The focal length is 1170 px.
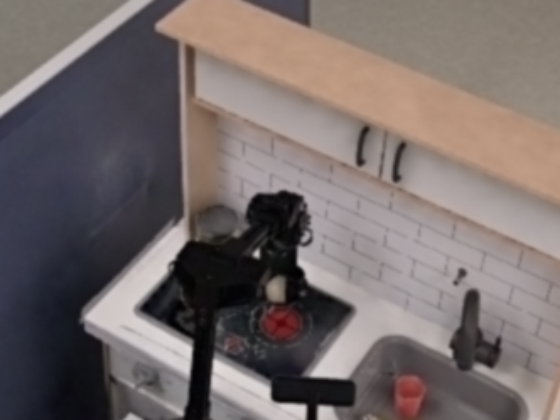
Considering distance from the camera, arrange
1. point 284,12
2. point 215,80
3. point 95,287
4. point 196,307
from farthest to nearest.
point 284,12
point 95,287
point 215,80
point 196,307

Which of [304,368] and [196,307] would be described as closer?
[196,307]

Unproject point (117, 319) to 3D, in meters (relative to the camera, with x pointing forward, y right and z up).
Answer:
(1.725, -0.236, -0.159)

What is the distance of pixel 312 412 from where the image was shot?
48.08 inches

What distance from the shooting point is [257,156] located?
1734 mm

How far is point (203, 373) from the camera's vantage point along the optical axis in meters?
1.362

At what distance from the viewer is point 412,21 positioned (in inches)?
135.78

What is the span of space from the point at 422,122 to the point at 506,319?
0.390 metres

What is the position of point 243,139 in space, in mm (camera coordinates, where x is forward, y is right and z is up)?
(1728, -53, 105)

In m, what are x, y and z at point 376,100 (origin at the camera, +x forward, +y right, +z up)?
(1.428, 0.119, 0.135)

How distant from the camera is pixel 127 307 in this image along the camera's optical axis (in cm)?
174.2

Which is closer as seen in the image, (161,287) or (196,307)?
(196,307)

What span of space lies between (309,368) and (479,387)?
0.808ft

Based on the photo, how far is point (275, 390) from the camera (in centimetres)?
124.1

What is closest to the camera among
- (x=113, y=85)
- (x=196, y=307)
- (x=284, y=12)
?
(x=196, y=307)

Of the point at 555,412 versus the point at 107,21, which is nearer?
the point at 555,412

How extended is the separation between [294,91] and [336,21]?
1.962 m

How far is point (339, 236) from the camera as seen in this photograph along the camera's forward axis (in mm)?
1741

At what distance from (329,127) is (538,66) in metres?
1.946

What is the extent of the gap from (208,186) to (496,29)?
186.9 centimetres

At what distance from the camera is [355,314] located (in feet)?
5.725

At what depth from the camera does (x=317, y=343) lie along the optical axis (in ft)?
5.584

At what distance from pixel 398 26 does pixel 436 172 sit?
6.663 ft
